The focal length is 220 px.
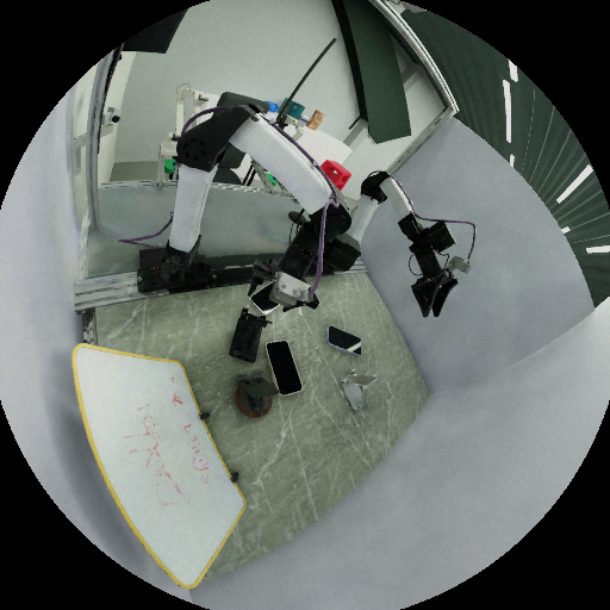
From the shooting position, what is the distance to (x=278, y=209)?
976mm

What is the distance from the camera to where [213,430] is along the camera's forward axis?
40.3cm

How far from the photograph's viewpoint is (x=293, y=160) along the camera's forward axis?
271 millimetres

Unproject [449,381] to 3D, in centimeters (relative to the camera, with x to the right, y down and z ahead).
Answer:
(68.3, 36.2, 83.8)

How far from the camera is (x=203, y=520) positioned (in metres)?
0.194

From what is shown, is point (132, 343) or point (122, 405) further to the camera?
point (132, 343)

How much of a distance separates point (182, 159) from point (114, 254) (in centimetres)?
42.1

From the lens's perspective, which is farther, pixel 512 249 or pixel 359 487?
pixel 512 249

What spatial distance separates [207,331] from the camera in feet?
1.694

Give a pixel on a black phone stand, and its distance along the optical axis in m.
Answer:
(246, 327), 0.574 m

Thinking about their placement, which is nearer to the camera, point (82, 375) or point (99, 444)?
point (99, 444)

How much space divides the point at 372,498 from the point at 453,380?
68.5 cm

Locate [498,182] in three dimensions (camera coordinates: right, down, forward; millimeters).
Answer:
(762, -481, 529)

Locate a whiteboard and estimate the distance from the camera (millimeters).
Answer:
(155, 497), 156 millimeters

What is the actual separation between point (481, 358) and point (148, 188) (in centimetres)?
154.5

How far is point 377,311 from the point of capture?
958 millimetres

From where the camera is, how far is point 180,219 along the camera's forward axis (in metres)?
0.350

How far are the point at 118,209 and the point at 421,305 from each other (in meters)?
0.994

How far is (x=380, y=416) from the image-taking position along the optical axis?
66.5cm
